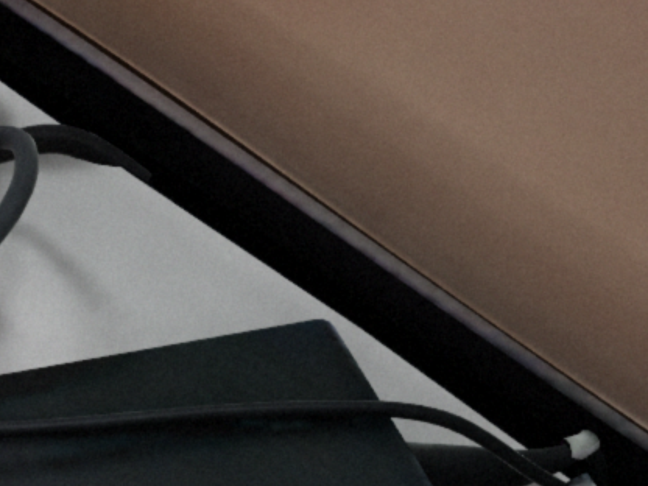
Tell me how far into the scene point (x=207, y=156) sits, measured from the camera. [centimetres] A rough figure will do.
68cm
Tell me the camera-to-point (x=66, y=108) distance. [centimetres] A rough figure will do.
74cm
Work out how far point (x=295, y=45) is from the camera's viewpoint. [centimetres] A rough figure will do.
73cm
